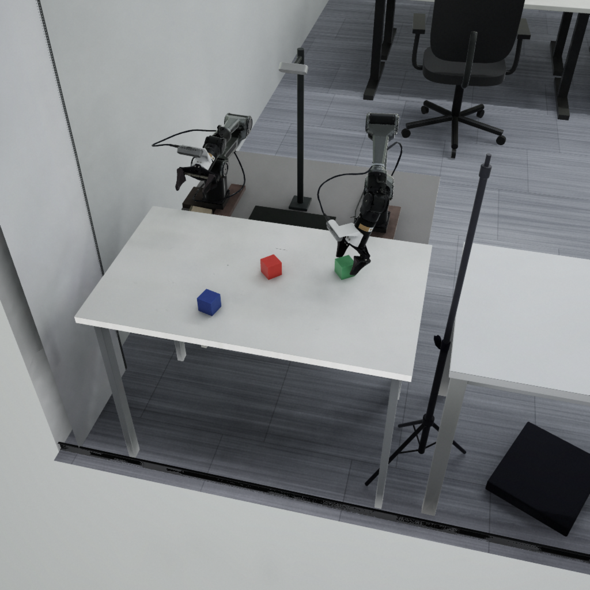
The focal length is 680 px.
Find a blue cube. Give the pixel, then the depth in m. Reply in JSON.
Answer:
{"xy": [212, 305], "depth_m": 2.009}

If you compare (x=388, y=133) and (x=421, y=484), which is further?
(x=421, y=484)

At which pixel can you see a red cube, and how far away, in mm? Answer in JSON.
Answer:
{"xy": [268, 265], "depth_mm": 2130}

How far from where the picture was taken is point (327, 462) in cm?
251.3

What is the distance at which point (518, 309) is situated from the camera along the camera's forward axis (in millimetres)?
2043

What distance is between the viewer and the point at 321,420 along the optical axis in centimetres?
265.8

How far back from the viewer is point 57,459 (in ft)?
8.290

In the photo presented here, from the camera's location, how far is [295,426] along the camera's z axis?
263.6cm

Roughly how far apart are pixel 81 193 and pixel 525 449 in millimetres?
1803

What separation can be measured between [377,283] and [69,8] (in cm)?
131.1

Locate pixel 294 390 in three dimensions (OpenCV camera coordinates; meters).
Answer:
(-0.001, 0.389, 2.771)

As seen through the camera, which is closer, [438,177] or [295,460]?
[295,460]

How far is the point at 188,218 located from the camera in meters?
2.411

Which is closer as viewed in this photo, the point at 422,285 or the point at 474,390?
the point at 422,285

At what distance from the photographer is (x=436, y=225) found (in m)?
3.627

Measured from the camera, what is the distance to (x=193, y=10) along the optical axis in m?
3.174

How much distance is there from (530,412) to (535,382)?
3.050 ft

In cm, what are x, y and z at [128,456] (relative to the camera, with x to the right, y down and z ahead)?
(-61.9, 59.8, 253.7)

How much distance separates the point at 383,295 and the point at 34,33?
1239 mm
